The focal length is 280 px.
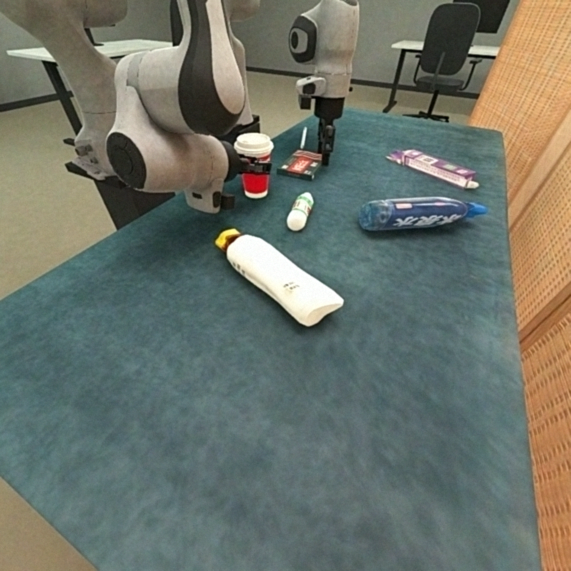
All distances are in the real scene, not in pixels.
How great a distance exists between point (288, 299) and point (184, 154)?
260 mm

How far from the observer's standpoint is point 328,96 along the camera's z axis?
68.4cm

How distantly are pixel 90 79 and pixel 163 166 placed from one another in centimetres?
41.4

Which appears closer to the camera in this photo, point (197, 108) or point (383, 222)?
point (197, 108)

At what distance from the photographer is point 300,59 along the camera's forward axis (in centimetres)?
68.9

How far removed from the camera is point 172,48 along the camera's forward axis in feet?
1.13

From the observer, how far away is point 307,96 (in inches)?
27.32

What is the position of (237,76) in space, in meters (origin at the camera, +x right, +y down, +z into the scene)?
(-0.061, -0.264, 0.357)

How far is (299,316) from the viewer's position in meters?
0.39

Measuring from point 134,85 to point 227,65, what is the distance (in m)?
0.13

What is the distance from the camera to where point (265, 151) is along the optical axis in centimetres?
60.6

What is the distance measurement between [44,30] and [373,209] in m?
0.68

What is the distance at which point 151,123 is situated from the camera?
0.38m

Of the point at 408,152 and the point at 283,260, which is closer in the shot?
the point at 283,260

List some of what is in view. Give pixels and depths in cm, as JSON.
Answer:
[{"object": "white bottle", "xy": [268, 277], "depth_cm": 42.5}, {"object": "purple carton box", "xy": [460, 181], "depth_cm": 75.5}, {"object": "blue plastic bottle", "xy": [425, 207], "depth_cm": 55.6}]

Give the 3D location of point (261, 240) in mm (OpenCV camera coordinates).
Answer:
(-41, -76, 477)

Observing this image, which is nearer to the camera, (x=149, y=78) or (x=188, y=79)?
(x=188, y=79)

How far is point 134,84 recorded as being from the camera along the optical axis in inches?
14.18
